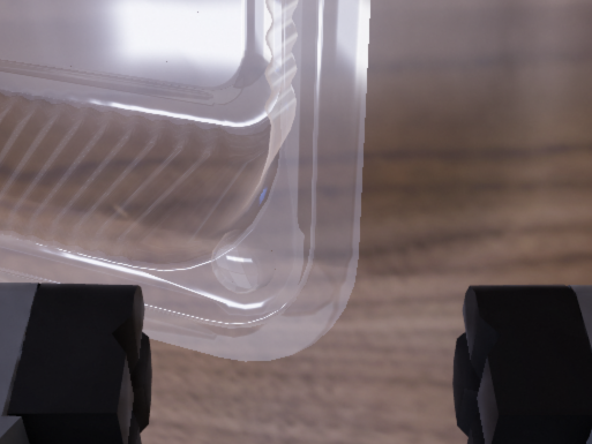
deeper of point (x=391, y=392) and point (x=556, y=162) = point (x=391, y=392)
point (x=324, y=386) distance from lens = 20.7 cm
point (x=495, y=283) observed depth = 18.2 cm
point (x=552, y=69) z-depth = 16.3 cm
